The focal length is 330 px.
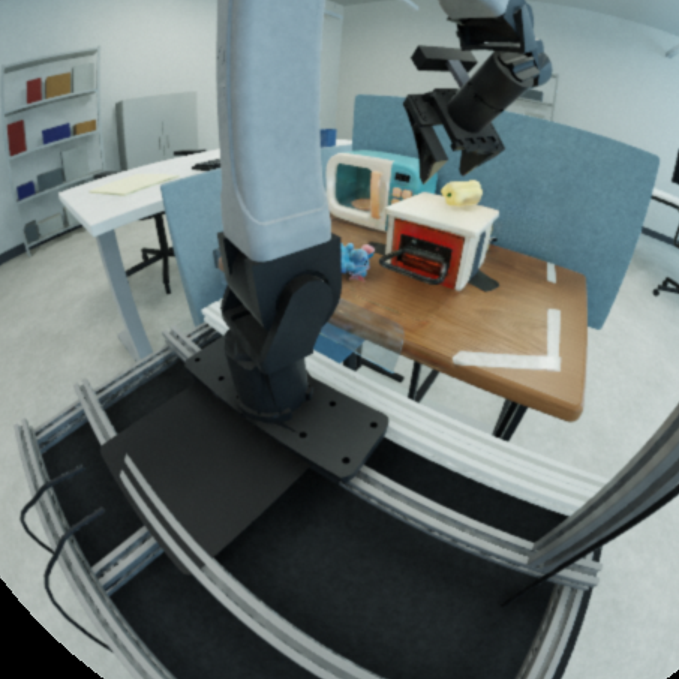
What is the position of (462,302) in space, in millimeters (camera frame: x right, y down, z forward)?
(174, -51, 445)

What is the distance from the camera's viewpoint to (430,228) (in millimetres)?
443

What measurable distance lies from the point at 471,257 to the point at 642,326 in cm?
188.7

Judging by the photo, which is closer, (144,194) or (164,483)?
(164,483)

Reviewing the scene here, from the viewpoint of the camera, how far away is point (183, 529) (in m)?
0.197

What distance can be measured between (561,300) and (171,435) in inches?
21.79

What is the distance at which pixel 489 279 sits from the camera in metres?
0.497

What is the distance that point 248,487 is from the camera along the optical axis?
23.3cm

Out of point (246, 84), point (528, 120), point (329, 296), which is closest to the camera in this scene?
point (246, 84)

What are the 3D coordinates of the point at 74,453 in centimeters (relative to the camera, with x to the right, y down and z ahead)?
(-28.5, 13.3, 26.7)

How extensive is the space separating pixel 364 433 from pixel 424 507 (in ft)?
0.243

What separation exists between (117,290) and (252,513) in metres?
1.059

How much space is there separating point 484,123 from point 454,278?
226mm

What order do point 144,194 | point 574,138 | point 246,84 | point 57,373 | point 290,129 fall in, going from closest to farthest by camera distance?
point 246,84
point 290,129
point 574,138
point 144,194
point 57,373

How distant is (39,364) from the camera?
118.5 centimetres

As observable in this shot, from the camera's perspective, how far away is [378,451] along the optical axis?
0.298 m

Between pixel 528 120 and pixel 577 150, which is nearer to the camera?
pixel 577 150

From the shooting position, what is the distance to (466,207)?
19.09 inches

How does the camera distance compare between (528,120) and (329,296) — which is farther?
(528,120)

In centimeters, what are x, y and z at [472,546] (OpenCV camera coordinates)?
(8.5, 14.9, 19.0)

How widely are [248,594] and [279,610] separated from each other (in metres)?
0.041

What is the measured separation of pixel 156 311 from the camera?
156.3 centimetres

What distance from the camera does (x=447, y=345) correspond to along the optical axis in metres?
0.373
